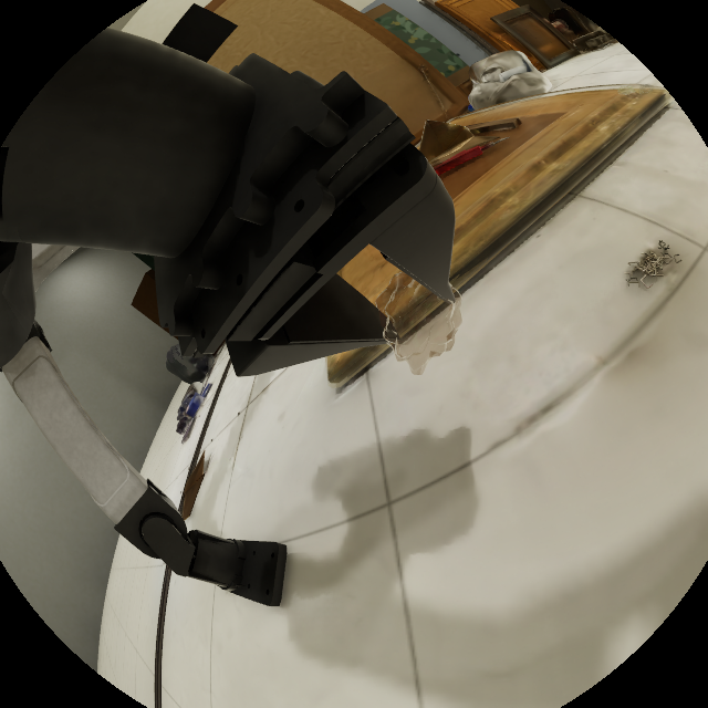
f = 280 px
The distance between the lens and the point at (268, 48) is 60.5 cm.
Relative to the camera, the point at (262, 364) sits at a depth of 8.7 cm.
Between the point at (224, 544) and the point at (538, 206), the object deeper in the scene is the point at (224, 544).
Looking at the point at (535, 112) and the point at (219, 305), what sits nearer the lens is the point at (219, 305).
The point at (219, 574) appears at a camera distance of 21.3 cm.
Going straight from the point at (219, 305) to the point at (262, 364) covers 3.2 cm.
